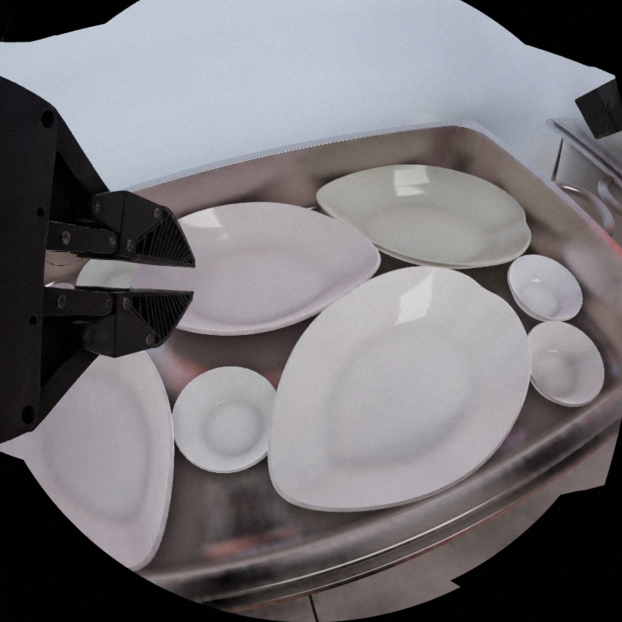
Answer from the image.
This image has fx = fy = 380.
sensor-to-oval dish located at (451,206) distance (millimeters) = 360
point (541,332) depth (from camera) (millimeters) = 251
point (48,269) camera distance (millimeters) = 317
point (378,418) distance from viewpoint (millimeters) = 237
point (315,393) camera range (millimeters) = 241
closer to camera (point (349,439) vs point (228,304)) = point (349,439)
point (346,476) z-depth (millimeters) = 209
